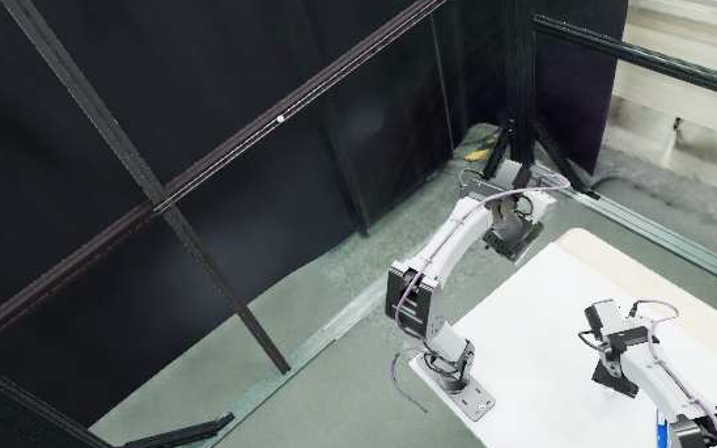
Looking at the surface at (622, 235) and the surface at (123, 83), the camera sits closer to the surface at (123, 83).
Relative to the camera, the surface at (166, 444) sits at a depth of 1.87 m.
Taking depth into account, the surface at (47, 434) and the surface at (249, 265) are 0.94 m apart.
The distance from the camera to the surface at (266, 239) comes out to 2.24 m.
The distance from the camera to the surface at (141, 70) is 1.60 m.
